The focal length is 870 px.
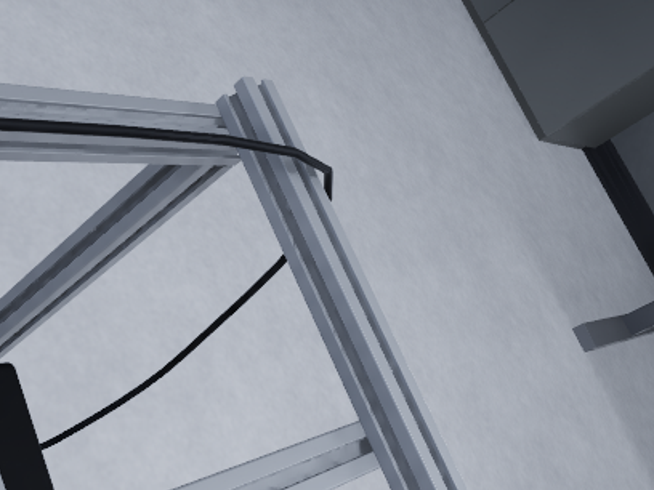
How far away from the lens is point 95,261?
43.7 centimetres

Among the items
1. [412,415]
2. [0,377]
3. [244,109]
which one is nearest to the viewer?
[412,415]

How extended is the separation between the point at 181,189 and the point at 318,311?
0.313 feet

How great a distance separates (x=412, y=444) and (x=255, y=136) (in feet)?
0.475

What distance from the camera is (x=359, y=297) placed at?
35.9 centimetres

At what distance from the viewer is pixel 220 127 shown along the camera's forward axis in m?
0.387

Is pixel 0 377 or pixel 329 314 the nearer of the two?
pixel 329 314

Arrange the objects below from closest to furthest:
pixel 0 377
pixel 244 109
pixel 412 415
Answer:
pixel 412 415 < pixel 244 109 < pixel 0 377

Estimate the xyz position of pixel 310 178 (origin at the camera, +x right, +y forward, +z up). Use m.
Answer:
(-0.007, 0.369, 0.028)

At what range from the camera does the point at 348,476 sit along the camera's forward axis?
1.065 ft

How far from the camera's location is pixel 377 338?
354 millimetres

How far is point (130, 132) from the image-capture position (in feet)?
0.926

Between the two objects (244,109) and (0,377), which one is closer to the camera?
(244,109)

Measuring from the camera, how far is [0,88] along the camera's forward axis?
0.295 meters

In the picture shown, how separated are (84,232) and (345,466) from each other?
0.632ft

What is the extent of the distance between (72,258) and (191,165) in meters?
0.104

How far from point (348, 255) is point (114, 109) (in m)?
0.110

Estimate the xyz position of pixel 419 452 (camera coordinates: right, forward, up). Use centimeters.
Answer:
(3.5, 32.9, -7.8)

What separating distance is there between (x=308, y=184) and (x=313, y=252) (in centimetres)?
3.4

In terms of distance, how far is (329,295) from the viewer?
1.172ft

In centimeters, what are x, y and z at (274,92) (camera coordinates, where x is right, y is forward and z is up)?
(-2.3, 38.2, 6.7)

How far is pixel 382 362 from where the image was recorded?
1.116ft
